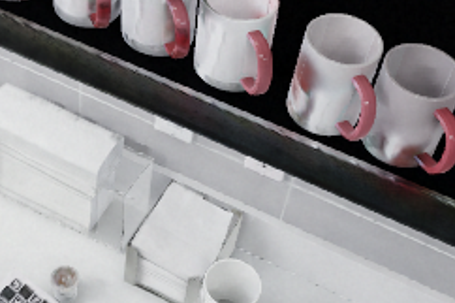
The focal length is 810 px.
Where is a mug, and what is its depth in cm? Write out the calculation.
Pixel: (328, 102)
Endpoints: (326, 135), (348, 15)
Size in pixels = √((348 − 326)² + (135 − 15)²) = 122 px
Real size ≈ 11.6 cm
Distance from the camera = focal length × real size / size in pixels = 810 × 11.6 / 122 = 77.0 cm
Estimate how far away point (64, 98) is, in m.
1.440
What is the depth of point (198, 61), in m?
0.808
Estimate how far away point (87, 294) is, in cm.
135.3
